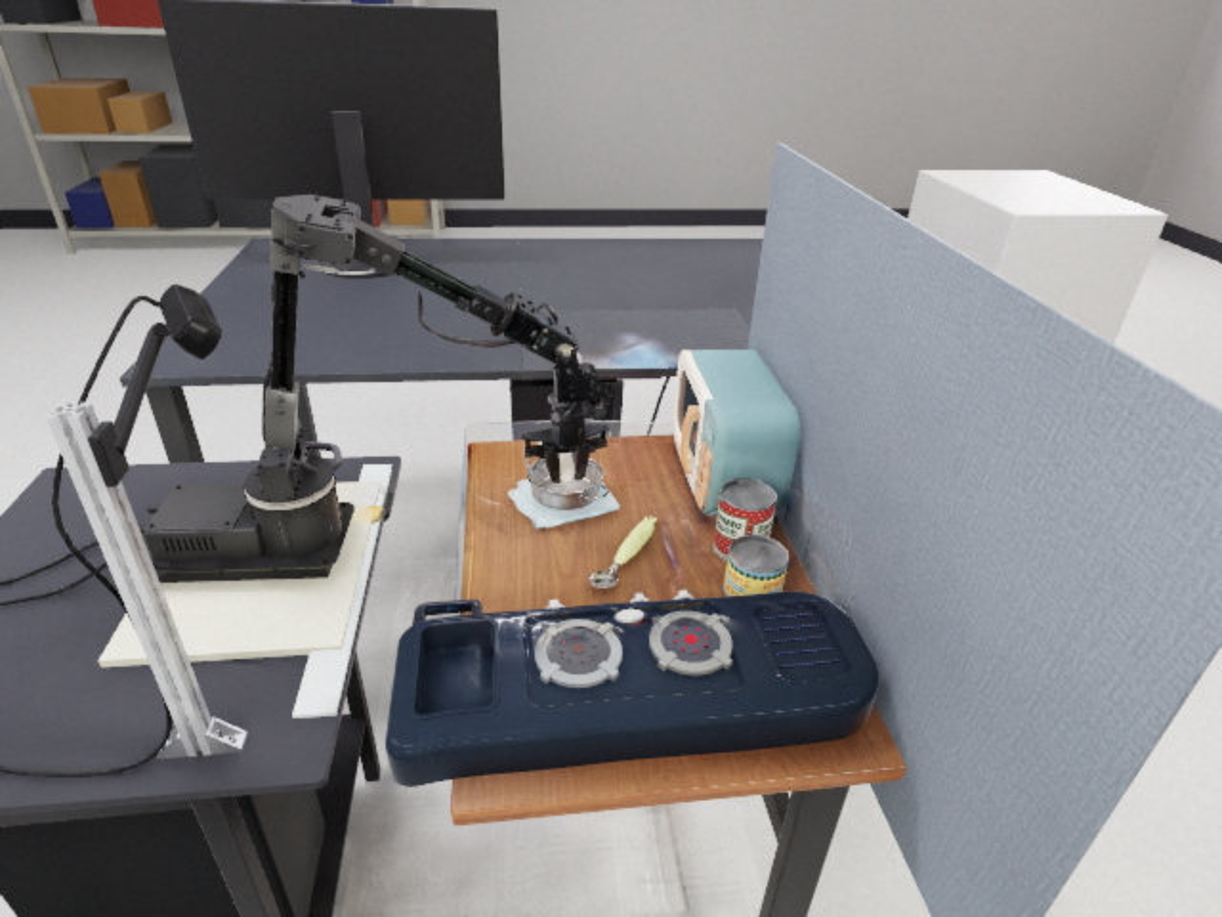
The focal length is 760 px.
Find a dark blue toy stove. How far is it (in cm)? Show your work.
Pixel: (770, 669)
Opposite edges: (391, 697), (866, 646)
Span in pixels = √((866 − 391)² + (697 − 646)²) = 478 px
Physical span ≈ 45.1 cm
Distance = focal length × physical span ÷ span in pixels = 760 × 45.1 ÷ 478 = 71.7 cm
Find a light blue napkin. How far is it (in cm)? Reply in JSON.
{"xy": [526, 501], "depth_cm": 99.9}
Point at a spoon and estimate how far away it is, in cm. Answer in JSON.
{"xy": [610, 574], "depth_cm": 88.1}
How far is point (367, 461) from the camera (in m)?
1.09
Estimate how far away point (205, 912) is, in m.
0.94
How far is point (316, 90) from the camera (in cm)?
145.5
